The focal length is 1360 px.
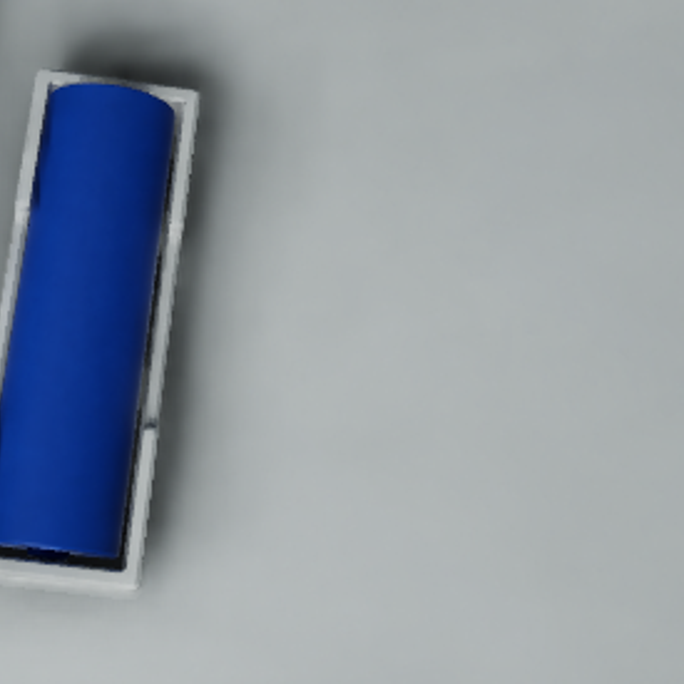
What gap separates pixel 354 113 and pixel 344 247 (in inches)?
0.67

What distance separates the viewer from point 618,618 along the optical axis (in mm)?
161

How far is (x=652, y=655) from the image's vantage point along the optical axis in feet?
0.530

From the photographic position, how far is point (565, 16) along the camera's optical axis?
174 mm

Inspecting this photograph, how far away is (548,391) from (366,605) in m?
0.033

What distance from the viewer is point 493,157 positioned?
0.552 feet

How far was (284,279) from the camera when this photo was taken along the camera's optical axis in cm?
16.1

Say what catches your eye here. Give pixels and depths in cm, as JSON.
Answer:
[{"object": "thin blue rod", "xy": [90, 185], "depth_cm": 14.3}]

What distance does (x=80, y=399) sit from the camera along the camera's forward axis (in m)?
0.139

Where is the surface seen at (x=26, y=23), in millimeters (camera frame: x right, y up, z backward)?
(-38, 39, -160)

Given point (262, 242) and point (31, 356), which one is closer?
point (31, 356)

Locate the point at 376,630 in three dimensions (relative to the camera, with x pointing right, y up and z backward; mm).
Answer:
(4, -31, -156)

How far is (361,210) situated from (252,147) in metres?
0.015

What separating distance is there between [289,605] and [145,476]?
0.080 ft

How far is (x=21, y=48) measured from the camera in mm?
160

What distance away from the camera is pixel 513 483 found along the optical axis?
6.37 inches

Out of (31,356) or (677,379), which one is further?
(677,379)
